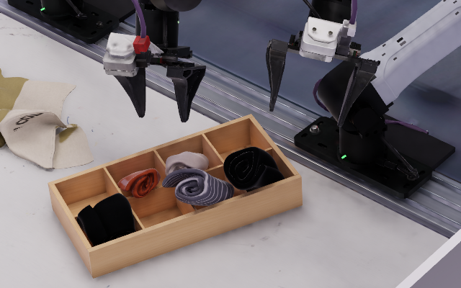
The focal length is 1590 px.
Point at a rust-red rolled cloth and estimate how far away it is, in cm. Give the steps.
Position in the image: (140, 186)
Edge pixels: (125, 191), (159, 174)
Apparent size = √((159 − 125)² + (191 − 174)²) = 38 px
Real size ≈ 5.3 cm
Depth = focal length × real size / apparent size = 1590 × 5.3 / 38 = 221.8 cm
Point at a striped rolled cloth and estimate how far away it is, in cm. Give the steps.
Position in the image: (191, 182)
Edge pixels: (168, 174), (223, 200)
Apparent size = √((223 − 168)² + (200 − 174)²) = 61 px
Real size ≈ 8.2 cm
Depth = focal length × real size / apparent size = 1590 × 8.2 / 61 = 213.7 cm
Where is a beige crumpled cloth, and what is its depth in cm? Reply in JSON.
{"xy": [30, 119], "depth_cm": 229.0}
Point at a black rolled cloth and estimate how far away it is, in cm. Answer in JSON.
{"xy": [251, 166], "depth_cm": 211.2}
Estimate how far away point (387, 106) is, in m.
2.144
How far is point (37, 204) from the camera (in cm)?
219.6
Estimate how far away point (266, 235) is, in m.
2.124
